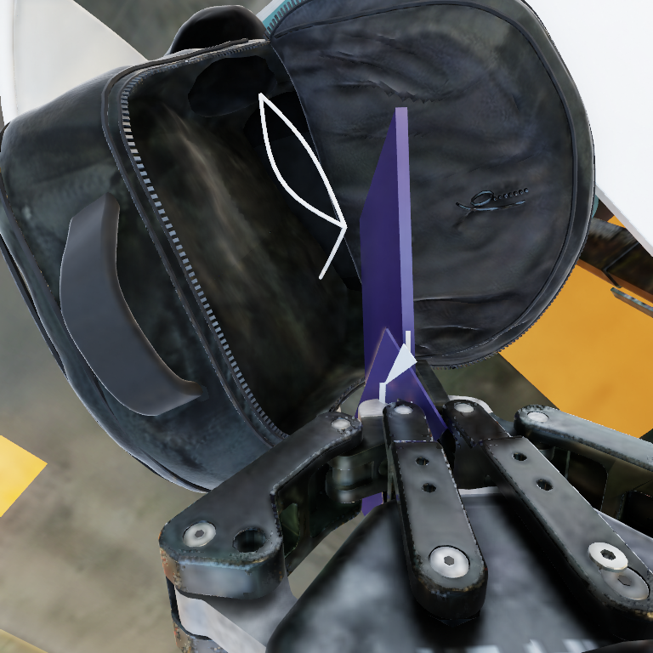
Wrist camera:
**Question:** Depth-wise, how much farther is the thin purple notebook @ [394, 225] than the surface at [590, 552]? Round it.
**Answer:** Just about 9 cm.

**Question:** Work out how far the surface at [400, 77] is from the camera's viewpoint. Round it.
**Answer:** Around 31 cm.

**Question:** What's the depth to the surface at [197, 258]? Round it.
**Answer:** The camera is 34 cm from the surface at [197, 258].

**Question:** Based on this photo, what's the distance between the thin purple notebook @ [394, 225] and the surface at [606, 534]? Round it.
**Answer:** Close to 12 cm.

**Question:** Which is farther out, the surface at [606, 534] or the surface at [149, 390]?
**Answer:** My answer is the surface at [149, 390].

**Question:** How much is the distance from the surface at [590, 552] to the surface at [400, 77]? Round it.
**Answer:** It comes to 31 cm.

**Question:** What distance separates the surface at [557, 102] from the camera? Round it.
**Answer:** 30 cm from the camera.

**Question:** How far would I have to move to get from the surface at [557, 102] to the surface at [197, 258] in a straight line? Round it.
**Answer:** ~27 cm

